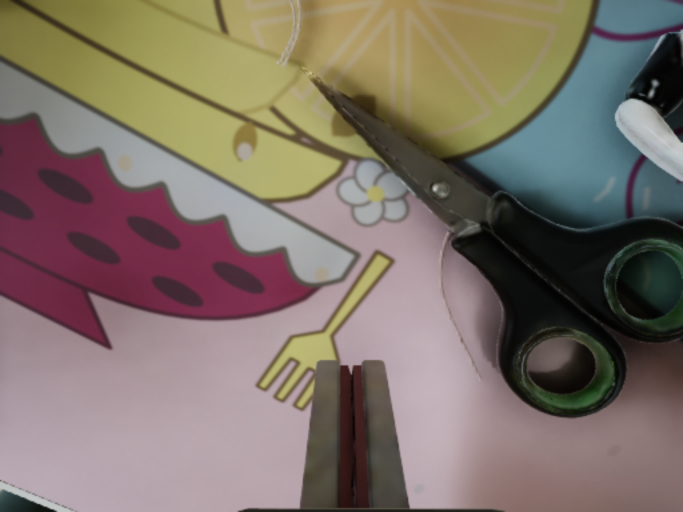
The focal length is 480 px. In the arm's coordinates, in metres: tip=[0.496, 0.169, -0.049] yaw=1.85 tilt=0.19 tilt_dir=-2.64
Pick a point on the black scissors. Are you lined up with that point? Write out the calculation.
Black scissors: at (531, 303)
Going straight down, the gripper lands at: (352, 336)
Error right in the image ~ 0.049 m
Error up in the image ~ 0.015 m
Image right, in the arm's axes = (cos(yaw), sin(yaw)) = (cos(1.85), sin(1.85)) = (-0.276, 0.961)
Image up, in the arm's axes = (-sin(yaw), cos(yaw)) = (-0.961, -0.276)
Move = error right * image right + error up * image up = 0.049 * (-0.276, 0.961) + 0.015 * (-0.961, -0.276) = (-0.028, 0.043) m
New position = tip + move = (0.496, 0.169) + (-0.028, 0.043) = (0.468, 0.212) m
Distance to move = sqrt((-0.028)**2 + 0.043**2) = 0.051 m
Lined up (within 0.02 m)? 0.051 >= 0.02, so no
